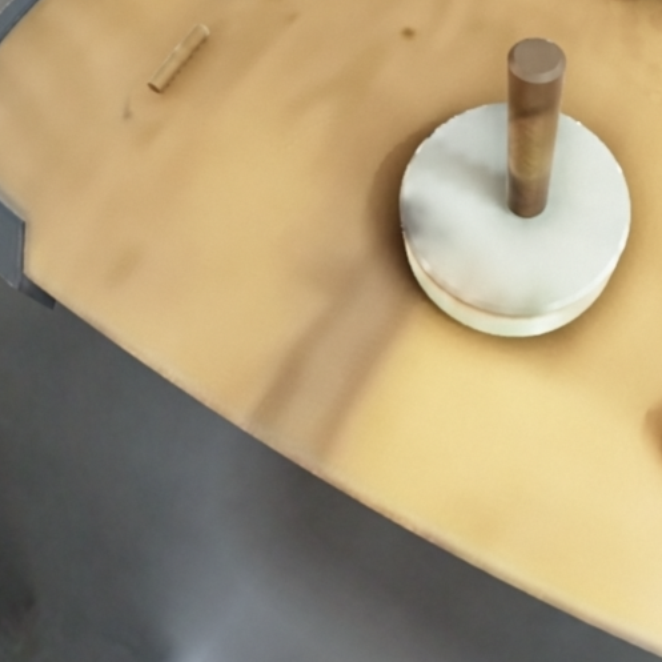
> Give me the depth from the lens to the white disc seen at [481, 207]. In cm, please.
7.8 centimeters
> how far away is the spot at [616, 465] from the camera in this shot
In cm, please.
7.4 centimeters
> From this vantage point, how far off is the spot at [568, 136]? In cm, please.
7.9 centimeters
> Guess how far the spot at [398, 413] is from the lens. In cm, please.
8.3 centimeters
